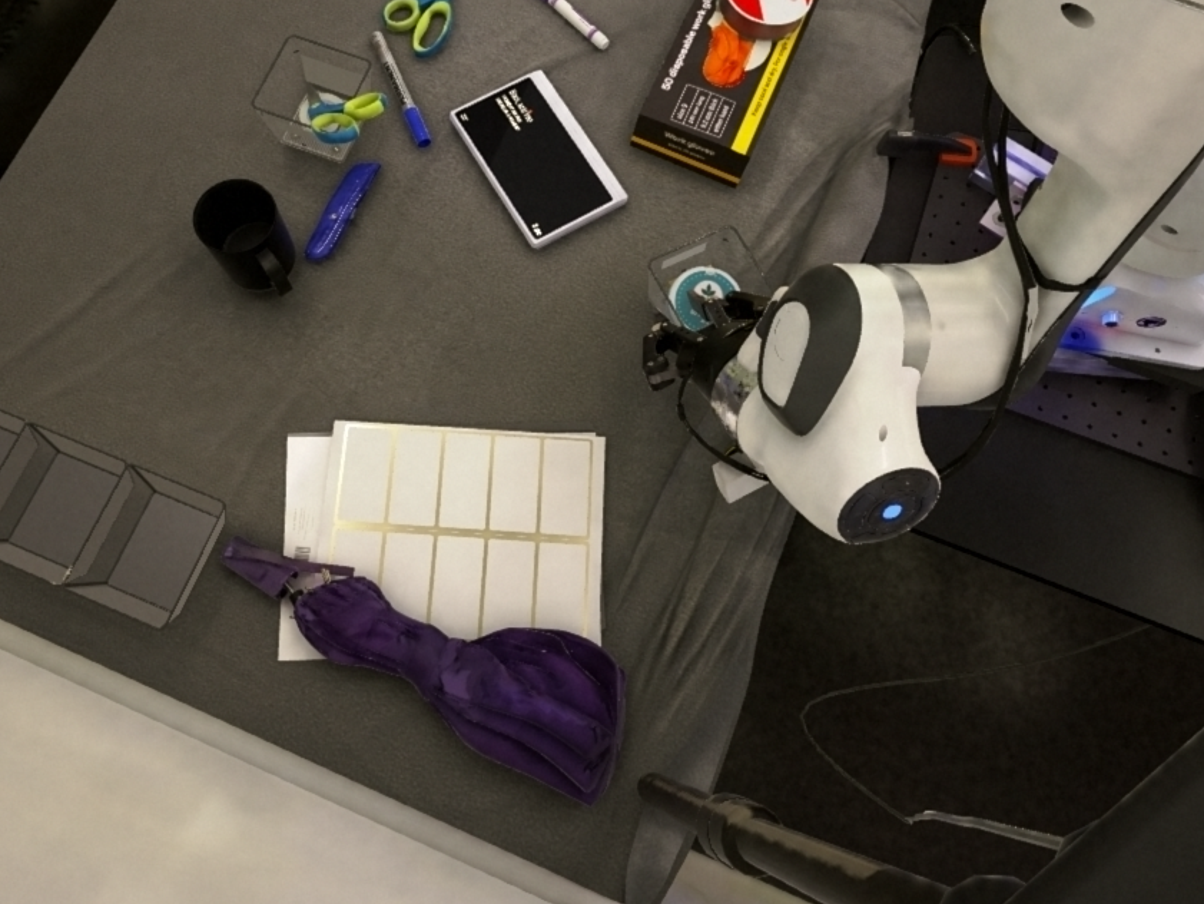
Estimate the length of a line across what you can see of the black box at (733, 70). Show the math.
True size ≈ 12.9 cm
Endpoints: (672, 44), (780, 91)
Apparent size = sqrt((780 - 672)^2 + (91 - 44)^2) = 118 px
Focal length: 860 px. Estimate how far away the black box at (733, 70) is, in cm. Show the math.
Distance = focal length * true size / apparent size = 860 * 12.9 / 118 = 94.0 cm
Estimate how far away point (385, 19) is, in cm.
102.0
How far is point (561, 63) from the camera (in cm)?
101.9
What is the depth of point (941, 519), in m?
0.862
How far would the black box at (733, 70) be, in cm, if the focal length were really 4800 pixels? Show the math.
Distance = focal length * true size / apparent size = 4800 * 12.9 / 118 = 524.7 cm
